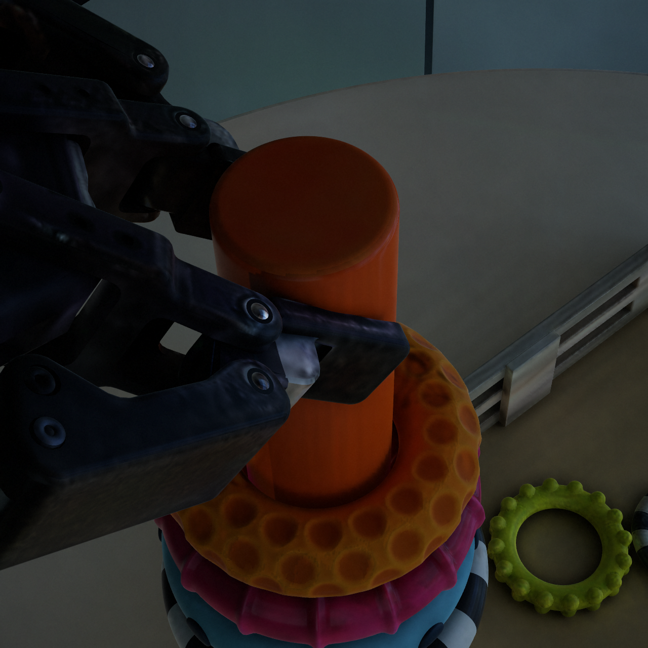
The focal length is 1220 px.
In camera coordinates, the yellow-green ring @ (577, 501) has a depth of 585 mm.
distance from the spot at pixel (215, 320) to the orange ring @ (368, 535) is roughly 104 mm
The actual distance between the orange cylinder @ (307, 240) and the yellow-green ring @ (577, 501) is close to 376 mm.
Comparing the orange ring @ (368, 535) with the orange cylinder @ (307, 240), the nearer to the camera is the orange cylinder.
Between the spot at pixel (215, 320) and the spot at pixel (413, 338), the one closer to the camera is the spot at pixel (215, 320).
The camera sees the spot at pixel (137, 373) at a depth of 236 mm.
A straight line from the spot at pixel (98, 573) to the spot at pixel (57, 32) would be 382 mm long.
